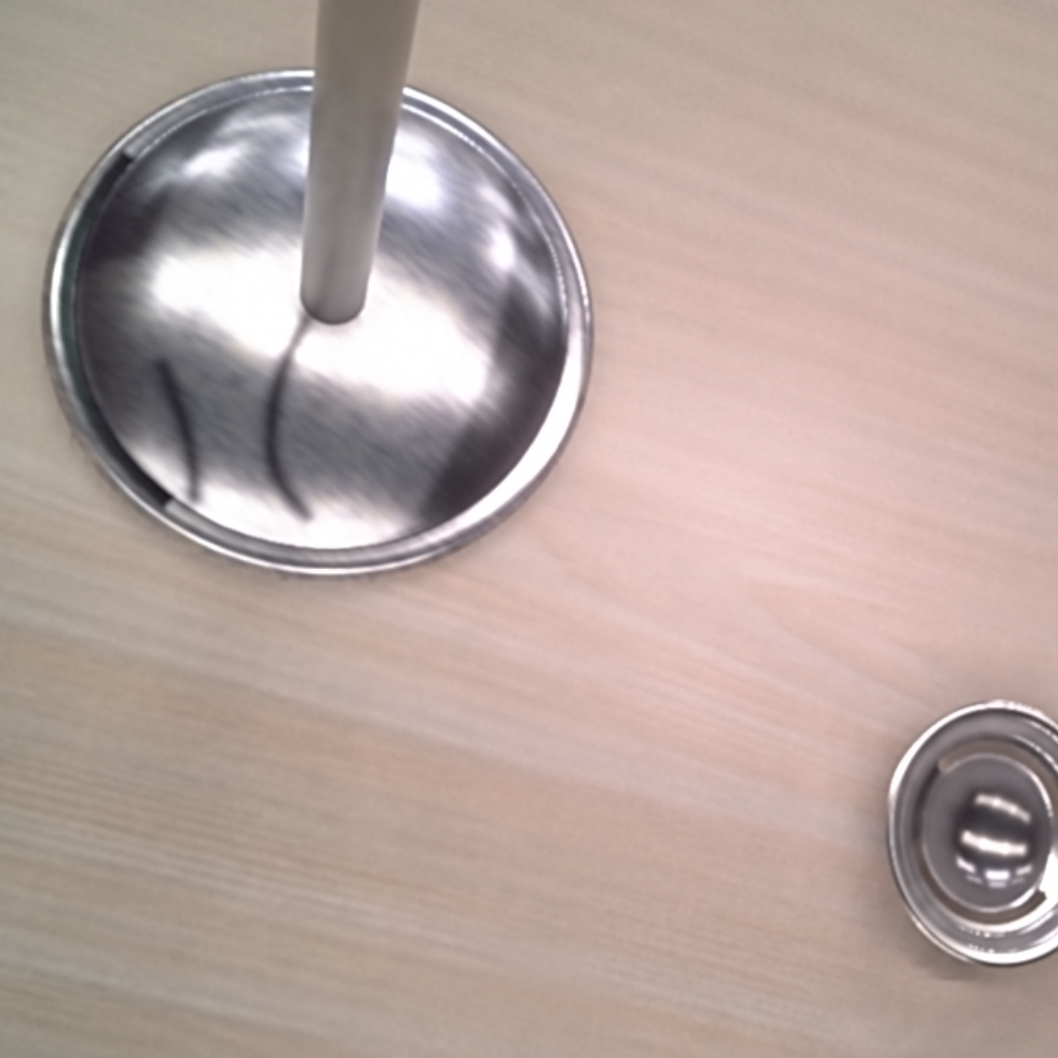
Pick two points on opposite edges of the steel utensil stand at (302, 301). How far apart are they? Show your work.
Actual size ≈ 14.9 cm
Endpoints: (168, 100), (466, 546)
Size in the image = √((466 − 168)² + (546 − 100)²) = 536 px
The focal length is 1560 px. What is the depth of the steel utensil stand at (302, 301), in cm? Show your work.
Distance from the camera = focal length × actual size / size in the image = 1560 × 14.9 / 536 = 43.4 cm
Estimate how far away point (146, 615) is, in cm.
40.8
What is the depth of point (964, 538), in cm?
47.4
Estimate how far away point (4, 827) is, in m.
0.389
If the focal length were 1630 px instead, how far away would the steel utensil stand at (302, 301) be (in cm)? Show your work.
Distance from the camera = focal length × actual size / size in the image = 1630 × 14.9 / 536 = 45.3 cm
